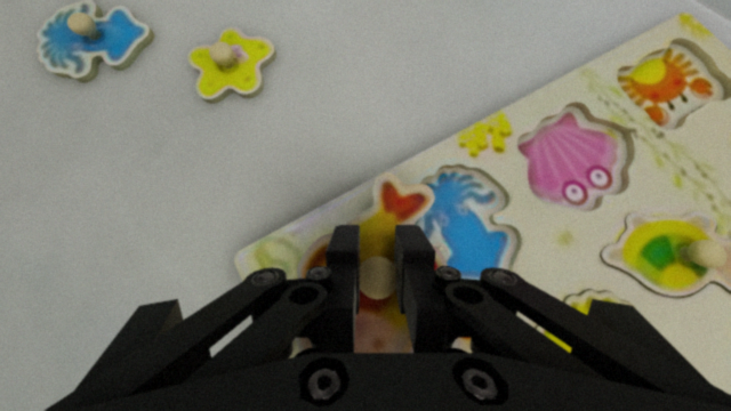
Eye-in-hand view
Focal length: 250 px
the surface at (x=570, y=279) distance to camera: 11.9 centimeters
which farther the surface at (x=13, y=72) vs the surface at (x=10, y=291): the surface at (x=13, y=72)
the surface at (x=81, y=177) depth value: 13.6 centimeters
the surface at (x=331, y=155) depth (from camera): 14.0 centimeters
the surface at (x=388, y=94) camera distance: 14.9 centimeters
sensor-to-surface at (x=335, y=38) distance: 15.7 centimeters
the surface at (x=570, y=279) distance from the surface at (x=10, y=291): 26.8 centimeters
